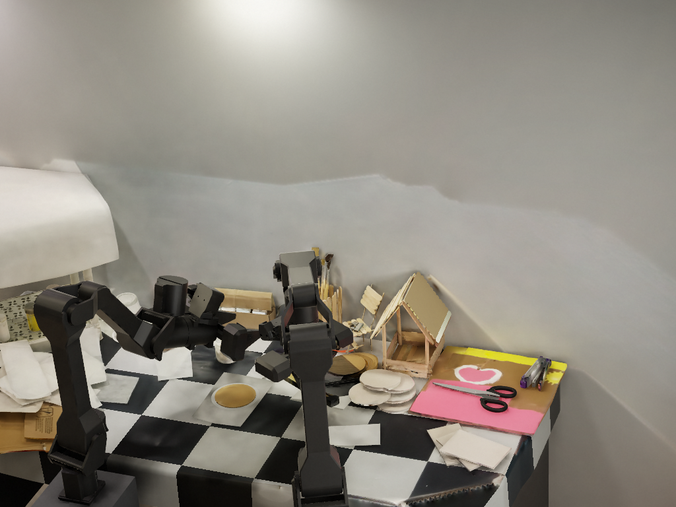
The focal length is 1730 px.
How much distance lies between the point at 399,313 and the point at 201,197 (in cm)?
45.7

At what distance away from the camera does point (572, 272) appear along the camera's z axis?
10.598 ft

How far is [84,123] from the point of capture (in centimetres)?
344.7

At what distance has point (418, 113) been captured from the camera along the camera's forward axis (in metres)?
3.18

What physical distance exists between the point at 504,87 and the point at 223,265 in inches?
29.16

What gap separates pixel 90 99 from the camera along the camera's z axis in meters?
3.41

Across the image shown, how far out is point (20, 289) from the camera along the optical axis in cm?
371.8

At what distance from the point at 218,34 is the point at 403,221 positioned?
0.50 metres

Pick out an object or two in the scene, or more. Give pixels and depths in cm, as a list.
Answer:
- thin rectangular sheet [209, 406]: 326.4 cm
- painted cardboard board [474, 367]: 331.5 cm
- black-handled scissors [483, 401]: 320.1 cm
- wooden stick house [424, 300]: 329.3 cm
- cardboard disc [350, 366]: 332.8 cm

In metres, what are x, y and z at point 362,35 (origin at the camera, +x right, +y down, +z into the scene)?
(0.045, -0.396, 3.139)

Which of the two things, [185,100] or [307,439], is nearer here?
[307,439]

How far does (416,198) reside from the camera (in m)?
3.27

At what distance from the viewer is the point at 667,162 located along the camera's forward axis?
305.5 cm

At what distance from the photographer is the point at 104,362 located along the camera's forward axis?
3426mm

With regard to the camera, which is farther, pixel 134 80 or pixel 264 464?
pixel 134 80

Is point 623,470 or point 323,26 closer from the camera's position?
point 323,26

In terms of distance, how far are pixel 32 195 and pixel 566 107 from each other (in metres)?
1.09

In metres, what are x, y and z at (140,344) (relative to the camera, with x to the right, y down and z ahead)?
(-0.349, 0.160, 3.051)
